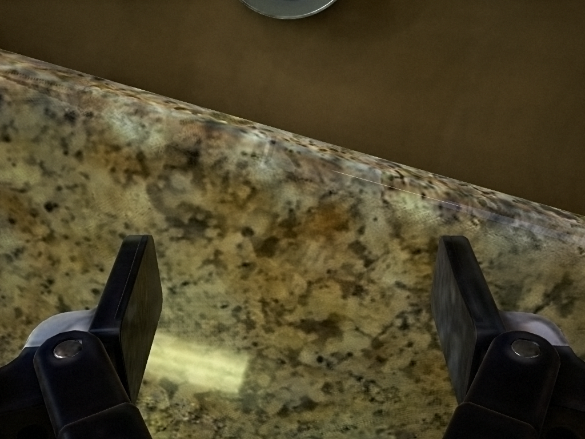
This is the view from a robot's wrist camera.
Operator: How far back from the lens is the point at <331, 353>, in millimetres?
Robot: It's roughly 294 millimeters from the lens.
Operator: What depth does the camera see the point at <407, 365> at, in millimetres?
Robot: Roughly 295 millimeters from the viewpoint.
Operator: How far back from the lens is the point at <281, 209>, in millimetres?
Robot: 260 millimeters, roughly.
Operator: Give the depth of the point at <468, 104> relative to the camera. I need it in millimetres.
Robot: The point at <468, 104> sits about 377 millimeters away.
